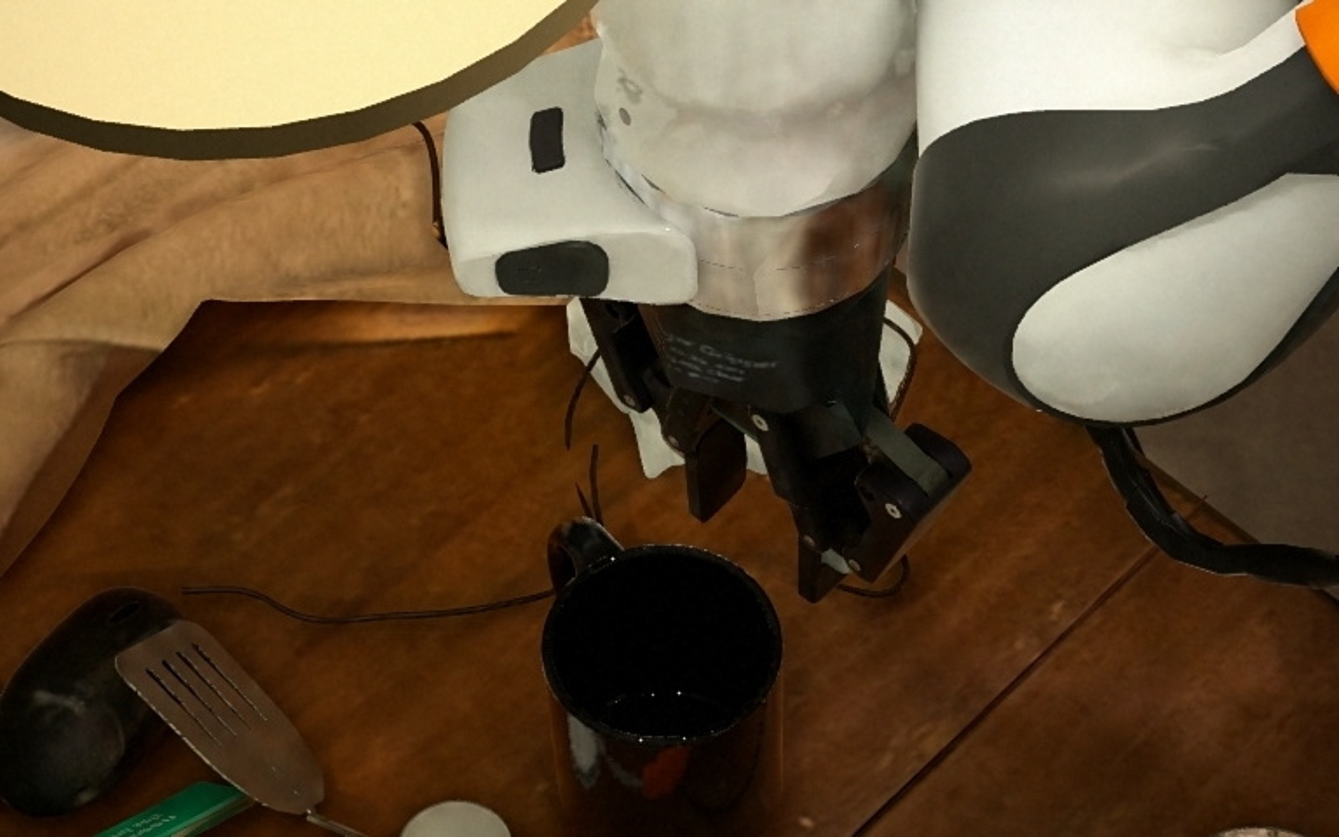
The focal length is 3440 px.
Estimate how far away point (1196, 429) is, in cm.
229.0
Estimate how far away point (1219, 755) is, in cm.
126.0
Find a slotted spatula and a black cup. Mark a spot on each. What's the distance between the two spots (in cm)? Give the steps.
Slotted spatula: at (267, 734), depth ≈ 125.8 cm
Black cup: at (687, 661), depth ≈ 126.1 cm
Gap across the image ≈ 15.6 cm
Depth gap = 126.1 − 125.8 = 0.3 cm
Distance = √(gap across the image² + depth gap²) = √(15.6² + 0.3²) = 15.6 cm
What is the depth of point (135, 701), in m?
1.257
